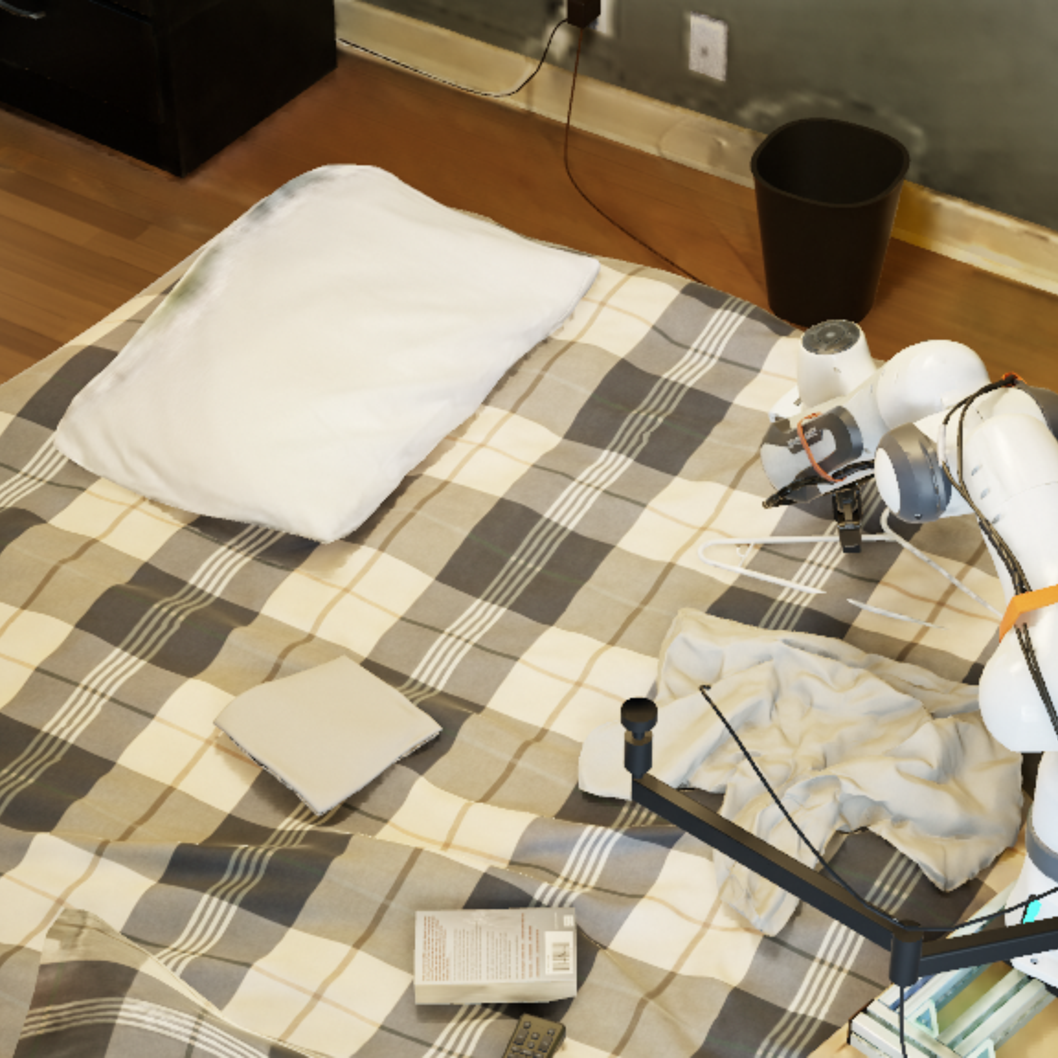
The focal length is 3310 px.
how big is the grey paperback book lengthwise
17 centimeters
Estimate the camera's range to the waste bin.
520 centimeters
